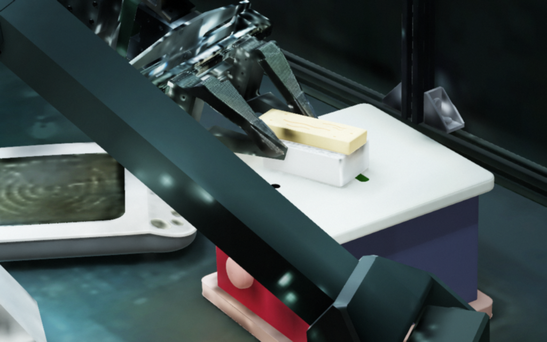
Estimate the distance that separates the point at column 300, row 246 and the point at column 215, row 277. I need it in m.

Roughly 0.43 m in a straight line.

Estimate the camera's range to the point at column 300, row 246. I need it in m.

It's 0.84 m away.

How far is it from the point at column 188, row 14 over to the point at column 239, row 82? I need it in m.

My estimate is 0.06 m.

How far does the camera sit from the point at column 196, row 21? I need it in m.

I'd estimate 1.21 m.

Could you tell me how far apart the point at column 387, row 222 and the point at column 466, row 166 really are? I need it in m.

Around 0.09 m.

